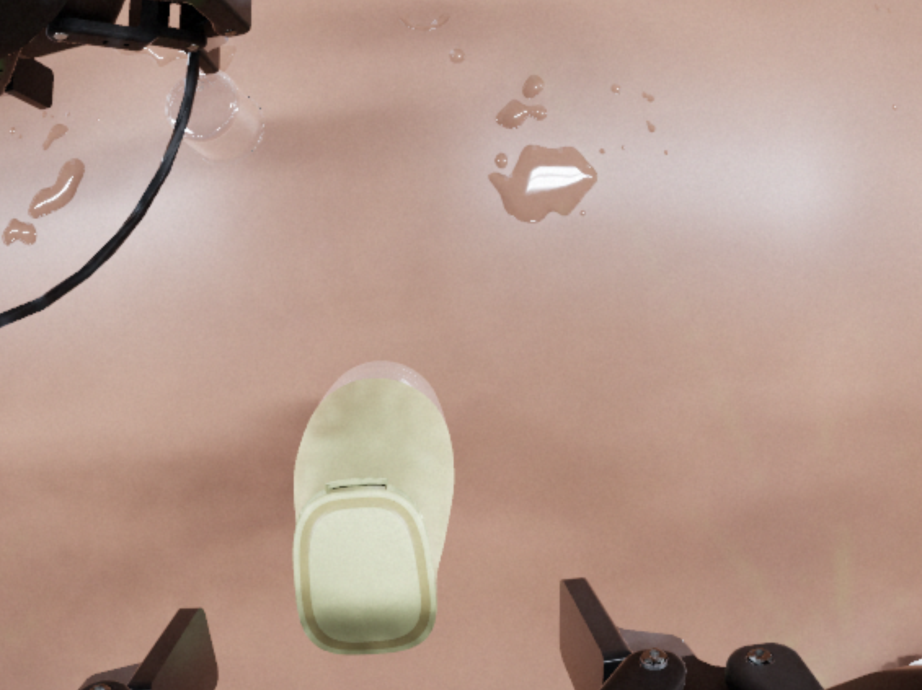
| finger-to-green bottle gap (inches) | 1 |
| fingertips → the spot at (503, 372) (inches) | 10 |
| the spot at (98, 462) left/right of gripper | left |
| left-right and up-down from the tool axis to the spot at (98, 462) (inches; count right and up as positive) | (-8, -1) |
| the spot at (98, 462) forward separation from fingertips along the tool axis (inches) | 9 |
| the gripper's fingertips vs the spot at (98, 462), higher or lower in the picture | lower |
